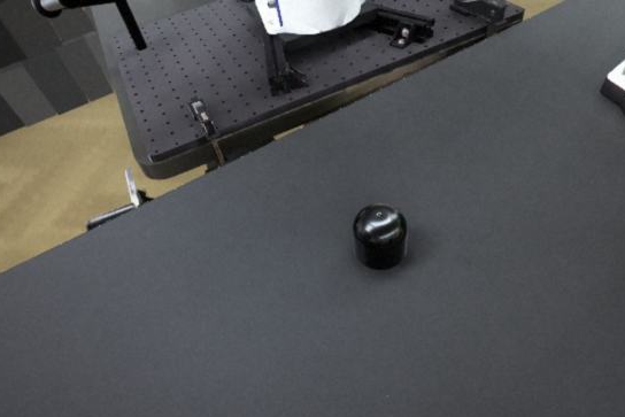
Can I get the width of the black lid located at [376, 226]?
The real width of the black lid located at [376, 226] is roughly 5.1 centimeters.
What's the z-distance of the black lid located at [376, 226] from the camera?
The depth of the black lid located at [376, 226] is 36.8 centimeters.
